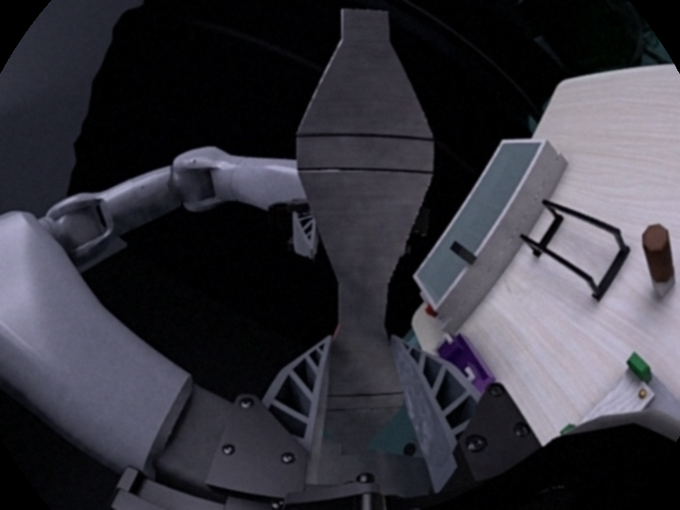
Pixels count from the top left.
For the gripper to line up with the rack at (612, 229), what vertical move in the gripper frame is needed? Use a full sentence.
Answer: Seen from the wrist camera, the rack sits off the gripper axis vertically, at 5.6 cm up.
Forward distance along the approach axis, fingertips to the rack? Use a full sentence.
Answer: In the gripper's forward direction, the gap from the tips to the rack measures 4.0 cm.
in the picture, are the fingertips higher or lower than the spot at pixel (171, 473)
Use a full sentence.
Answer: In the picture, the fingertips appear higher than the spot at pixel (171, 473).
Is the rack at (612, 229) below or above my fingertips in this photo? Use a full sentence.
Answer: The rack at (612, 229) appears above the fingertips in the photo.
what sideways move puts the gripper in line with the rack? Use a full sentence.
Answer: The horizontal offset in the image from the tool tip to the rack is 23.9 cm right.
